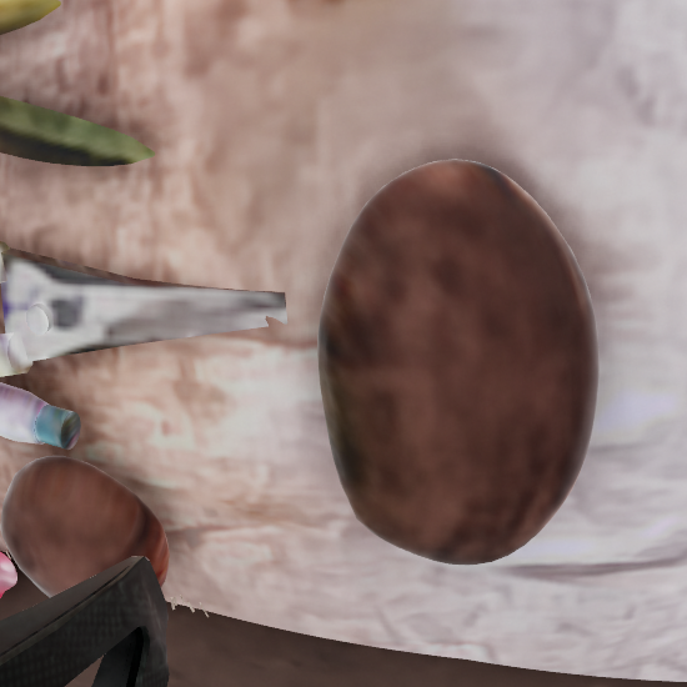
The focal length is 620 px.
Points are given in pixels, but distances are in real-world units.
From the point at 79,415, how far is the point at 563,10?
20.3cm

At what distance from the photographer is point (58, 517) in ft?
0.621

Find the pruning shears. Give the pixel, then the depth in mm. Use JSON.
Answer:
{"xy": [54, 301], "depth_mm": 190}

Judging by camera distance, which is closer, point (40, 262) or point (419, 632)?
point (40, 262)

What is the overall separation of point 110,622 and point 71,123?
134 mm

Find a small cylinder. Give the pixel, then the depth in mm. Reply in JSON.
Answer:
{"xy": [1, 419], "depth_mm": 196}

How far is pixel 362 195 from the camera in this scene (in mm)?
165

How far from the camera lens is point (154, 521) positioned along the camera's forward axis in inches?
8.18

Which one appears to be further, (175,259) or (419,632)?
(419,632)

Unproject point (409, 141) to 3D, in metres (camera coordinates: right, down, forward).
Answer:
(0.016, -0.053, 0.157)

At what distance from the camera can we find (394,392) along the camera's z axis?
0.464 ft

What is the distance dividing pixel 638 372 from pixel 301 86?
126 millimetres

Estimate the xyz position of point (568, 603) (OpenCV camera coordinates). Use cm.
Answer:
(8.0, 9.8, 20.6)

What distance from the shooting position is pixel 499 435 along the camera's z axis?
5.30 inches

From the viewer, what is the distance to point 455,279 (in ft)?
0.435

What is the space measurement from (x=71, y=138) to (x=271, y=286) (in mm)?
74

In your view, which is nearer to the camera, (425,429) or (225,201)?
(425,429)

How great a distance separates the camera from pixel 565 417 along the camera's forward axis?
13.5 cm

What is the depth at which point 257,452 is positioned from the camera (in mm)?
200
